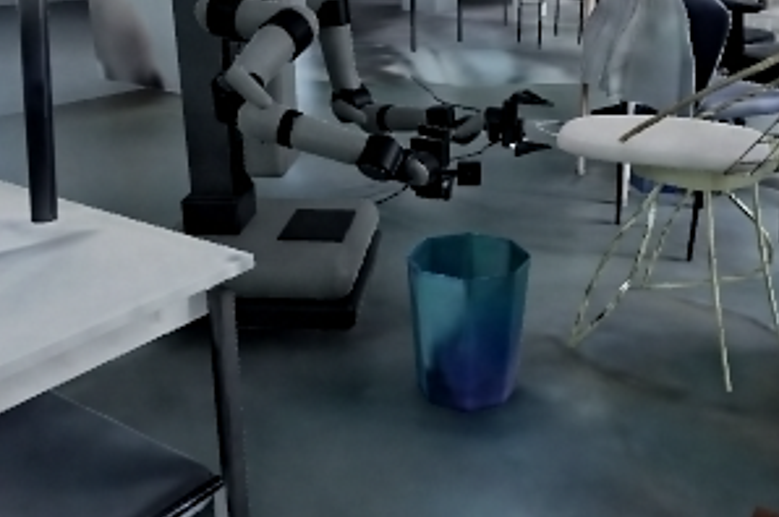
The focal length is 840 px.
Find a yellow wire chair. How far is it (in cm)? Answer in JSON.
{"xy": [707, 181], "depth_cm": 156.3}
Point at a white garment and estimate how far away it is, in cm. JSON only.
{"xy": [641, 58], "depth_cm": 209.9}
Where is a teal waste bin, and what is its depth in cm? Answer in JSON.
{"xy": [464, 327], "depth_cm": 152.7}
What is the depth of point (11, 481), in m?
1.203
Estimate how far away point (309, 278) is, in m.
1.763
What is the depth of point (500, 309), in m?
1.535
